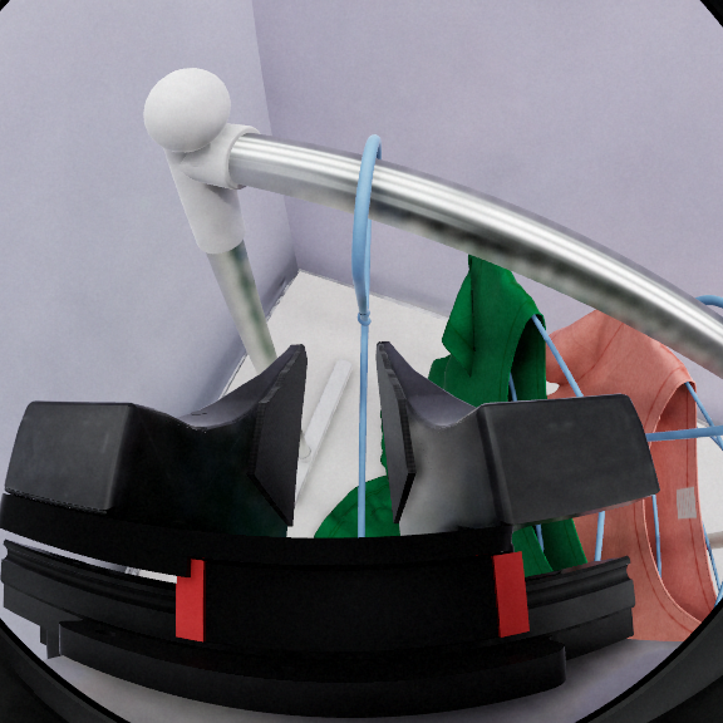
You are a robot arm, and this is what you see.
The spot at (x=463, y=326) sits twenty-three centimetres from the gripper's fingertips.
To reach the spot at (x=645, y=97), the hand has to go right.
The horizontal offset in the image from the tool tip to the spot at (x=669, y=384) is twenty-six centimetres to the right.
